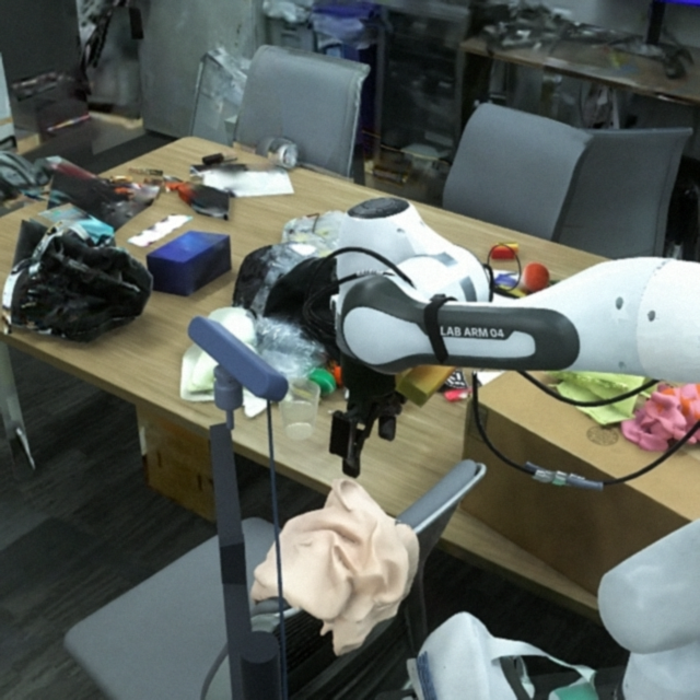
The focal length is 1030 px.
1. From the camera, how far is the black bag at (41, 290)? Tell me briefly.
About 2.42 m.
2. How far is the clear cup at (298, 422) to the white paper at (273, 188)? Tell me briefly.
Roughly 1.27 m in a straight line.
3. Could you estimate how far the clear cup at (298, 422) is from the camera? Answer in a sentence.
Its depth is about 2.08 m.
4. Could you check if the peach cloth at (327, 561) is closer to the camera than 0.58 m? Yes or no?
No.
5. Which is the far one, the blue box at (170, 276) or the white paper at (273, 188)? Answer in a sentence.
The white paper is more distant.
